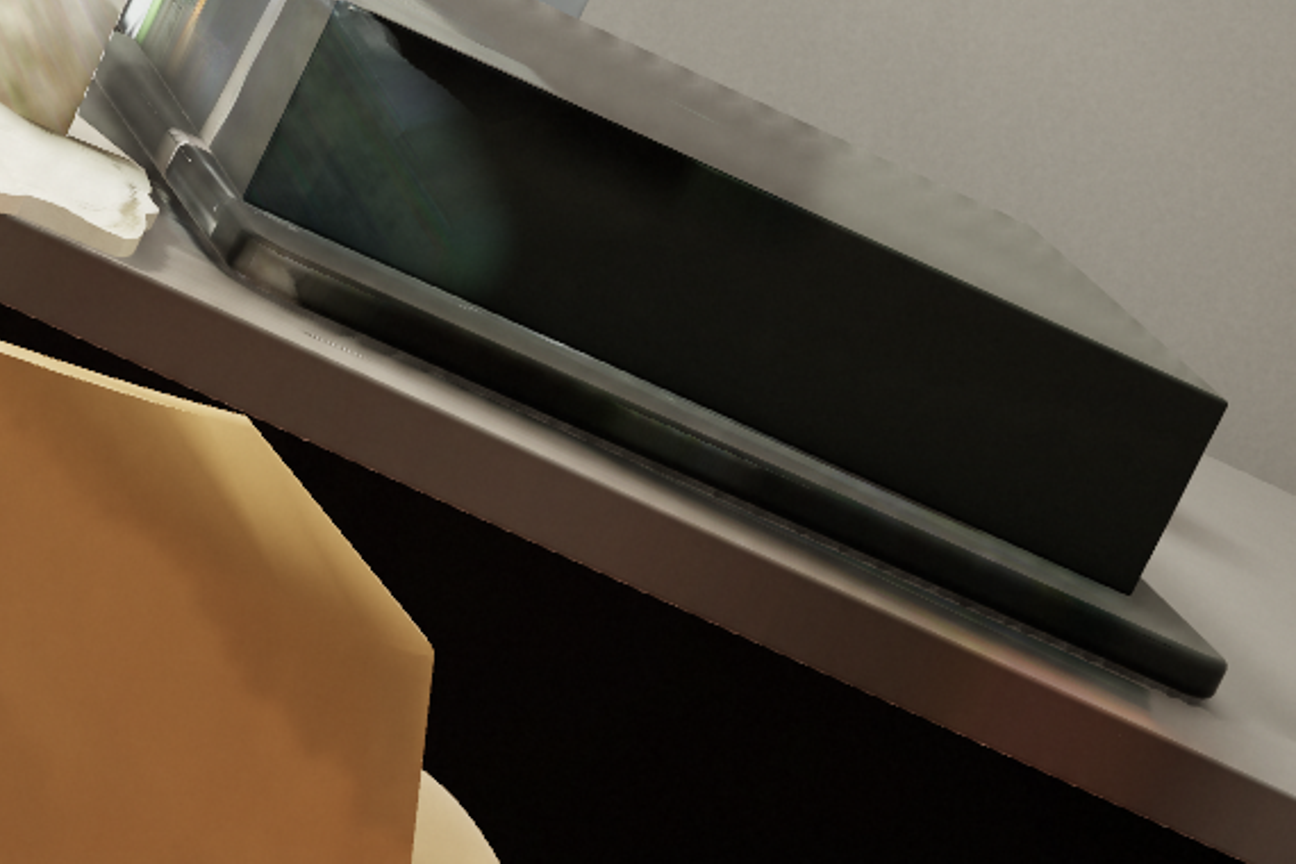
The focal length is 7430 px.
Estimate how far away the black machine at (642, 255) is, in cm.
298.0
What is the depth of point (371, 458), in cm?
262.7
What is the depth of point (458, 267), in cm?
276.4
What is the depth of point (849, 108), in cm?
351.0
